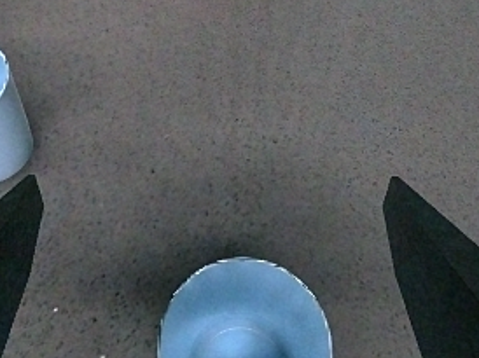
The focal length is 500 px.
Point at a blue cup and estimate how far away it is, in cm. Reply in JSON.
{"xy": [257, 327], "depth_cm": 30.4}
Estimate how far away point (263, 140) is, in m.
0.39
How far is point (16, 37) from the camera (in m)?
0.46
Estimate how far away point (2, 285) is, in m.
0.10
